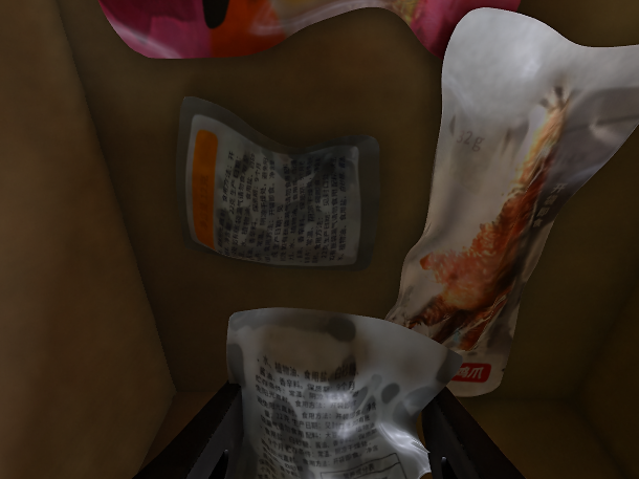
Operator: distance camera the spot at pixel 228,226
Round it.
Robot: 12cm.
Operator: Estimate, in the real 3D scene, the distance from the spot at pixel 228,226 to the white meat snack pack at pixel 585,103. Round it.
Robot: 12cm.
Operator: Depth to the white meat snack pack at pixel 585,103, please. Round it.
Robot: 9cm.
